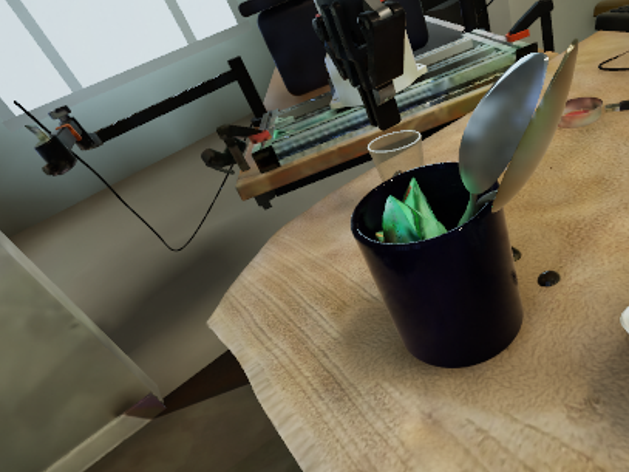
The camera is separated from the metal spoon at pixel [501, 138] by 12.1 cm.
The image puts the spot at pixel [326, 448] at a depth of 23.3 cm.
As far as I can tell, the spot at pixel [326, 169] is 77.1 cm from the camera.
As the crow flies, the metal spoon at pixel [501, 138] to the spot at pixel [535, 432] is 14.7 cm.
